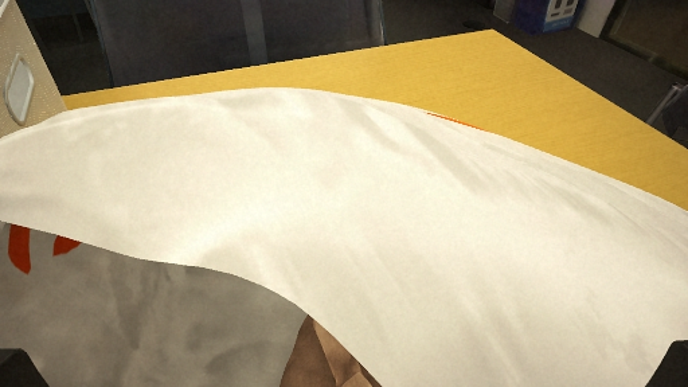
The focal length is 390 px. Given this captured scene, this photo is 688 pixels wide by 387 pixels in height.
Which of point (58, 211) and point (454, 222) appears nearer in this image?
point (58, 211)

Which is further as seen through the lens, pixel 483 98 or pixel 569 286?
pixel 483 98

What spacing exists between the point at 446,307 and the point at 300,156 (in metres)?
0.064

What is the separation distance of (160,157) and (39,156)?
0.091 ft

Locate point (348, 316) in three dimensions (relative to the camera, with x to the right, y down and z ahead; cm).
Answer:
(0.1, 2.7, 8.7)

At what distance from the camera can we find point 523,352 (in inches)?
3.92

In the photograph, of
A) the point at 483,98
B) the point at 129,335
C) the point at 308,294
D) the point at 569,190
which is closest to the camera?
the point at 308,294

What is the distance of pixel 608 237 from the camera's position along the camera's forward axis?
0.130 metres

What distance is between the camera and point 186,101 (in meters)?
0.125

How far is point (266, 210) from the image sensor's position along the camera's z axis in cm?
11.2

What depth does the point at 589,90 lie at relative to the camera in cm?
60.1

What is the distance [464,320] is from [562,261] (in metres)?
0.045

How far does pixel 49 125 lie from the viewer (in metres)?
0.101

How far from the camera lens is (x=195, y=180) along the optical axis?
0.114m

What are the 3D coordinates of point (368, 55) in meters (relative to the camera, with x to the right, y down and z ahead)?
(0.044, -0.241, 0.684)

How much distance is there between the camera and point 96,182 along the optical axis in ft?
0.331

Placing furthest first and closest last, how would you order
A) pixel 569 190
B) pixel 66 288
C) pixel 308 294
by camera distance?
pixel 66 288 > pixel 569 190 > pixel 308 294

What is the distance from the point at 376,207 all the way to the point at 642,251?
8.9 cm

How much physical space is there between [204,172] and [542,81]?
643 mm

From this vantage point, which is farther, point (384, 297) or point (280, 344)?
point (280, 344)

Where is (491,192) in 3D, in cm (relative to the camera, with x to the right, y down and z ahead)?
(5.1, 0.0, 13.5)

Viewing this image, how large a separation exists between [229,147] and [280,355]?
229 mm

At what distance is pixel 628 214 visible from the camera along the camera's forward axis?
0.143m
